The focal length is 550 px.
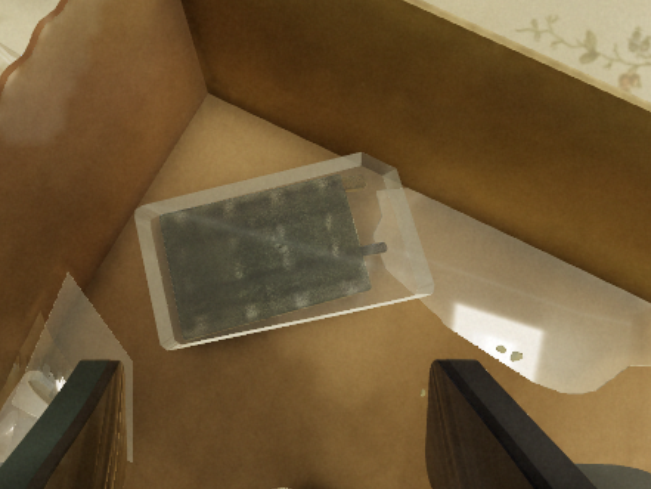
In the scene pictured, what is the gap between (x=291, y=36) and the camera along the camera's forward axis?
0.483ft

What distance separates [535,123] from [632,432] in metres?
0.12

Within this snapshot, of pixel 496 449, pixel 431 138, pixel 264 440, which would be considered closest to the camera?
pixel 496 449

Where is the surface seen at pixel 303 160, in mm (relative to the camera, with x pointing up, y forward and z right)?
(32, 204, -9)

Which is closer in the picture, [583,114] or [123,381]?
[123,381]

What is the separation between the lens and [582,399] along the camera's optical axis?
0.20 metres

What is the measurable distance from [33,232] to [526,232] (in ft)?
0.51

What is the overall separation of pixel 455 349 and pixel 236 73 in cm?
11.9

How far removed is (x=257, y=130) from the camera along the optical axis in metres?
0.20

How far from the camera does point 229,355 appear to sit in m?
0.19

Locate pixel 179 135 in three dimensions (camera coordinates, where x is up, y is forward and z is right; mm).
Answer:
(42, 200, -55)

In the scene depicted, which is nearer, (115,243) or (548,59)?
(548,59)

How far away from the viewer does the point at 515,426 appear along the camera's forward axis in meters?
0.07

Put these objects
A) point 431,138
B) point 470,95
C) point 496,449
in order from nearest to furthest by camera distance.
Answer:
point 496,449 < point 470,95 < point 431,138

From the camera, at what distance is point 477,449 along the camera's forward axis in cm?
7.7

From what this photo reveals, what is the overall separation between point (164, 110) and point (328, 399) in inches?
4.42

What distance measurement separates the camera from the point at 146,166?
0.614 ft

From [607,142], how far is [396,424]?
4.27 inches

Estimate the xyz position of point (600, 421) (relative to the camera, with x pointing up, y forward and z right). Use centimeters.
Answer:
(-5.6, 19.5, 8.7)

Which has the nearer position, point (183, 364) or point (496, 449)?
point (496, 449)

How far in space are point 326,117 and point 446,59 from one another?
60mm

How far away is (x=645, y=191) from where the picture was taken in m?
0.14

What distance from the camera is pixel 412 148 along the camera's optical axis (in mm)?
175
